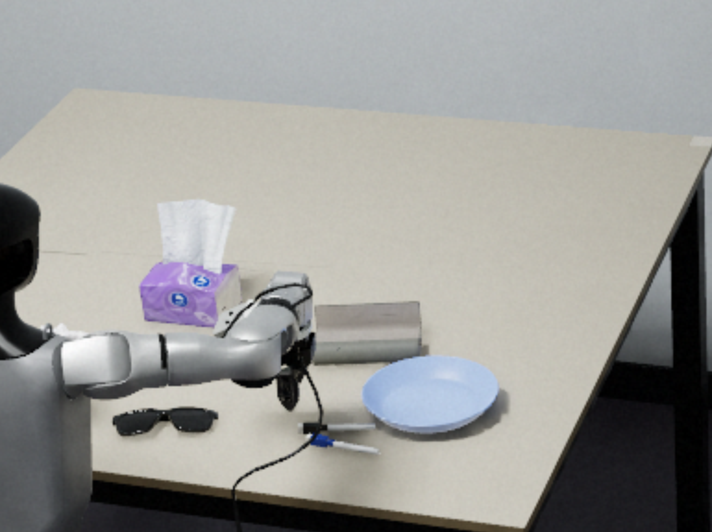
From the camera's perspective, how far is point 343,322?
4.008 metres

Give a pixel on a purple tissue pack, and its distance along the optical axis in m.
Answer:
[189, 248], 4.095 m

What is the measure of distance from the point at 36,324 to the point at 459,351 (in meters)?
0.642

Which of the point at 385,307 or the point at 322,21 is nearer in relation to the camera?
the point at 385,307

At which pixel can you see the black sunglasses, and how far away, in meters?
[126, 425], 3.827 meters

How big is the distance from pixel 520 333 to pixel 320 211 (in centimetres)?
51.7

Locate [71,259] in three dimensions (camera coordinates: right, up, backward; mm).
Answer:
(-438, 10, -4302)

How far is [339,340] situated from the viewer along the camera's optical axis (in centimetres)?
396.0

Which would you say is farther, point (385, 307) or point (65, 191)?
point (65, 191)

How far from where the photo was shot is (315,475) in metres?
3.699

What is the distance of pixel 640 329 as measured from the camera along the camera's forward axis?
524.1 cm

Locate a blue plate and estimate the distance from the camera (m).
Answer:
(409, 388), 3.873 m

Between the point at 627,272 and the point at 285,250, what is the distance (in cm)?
52.9

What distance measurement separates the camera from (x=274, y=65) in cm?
524.4

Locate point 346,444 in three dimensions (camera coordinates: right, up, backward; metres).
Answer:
(-0.012, -0.239, -3.744)

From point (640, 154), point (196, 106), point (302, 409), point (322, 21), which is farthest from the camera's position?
point (322, 21)

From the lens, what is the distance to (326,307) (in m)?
3.995

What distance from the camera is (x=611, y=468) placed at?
16.751ft

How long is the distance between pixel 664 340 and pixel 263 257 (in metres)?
1.220

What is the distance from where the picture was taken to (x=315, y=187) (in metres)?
4.458
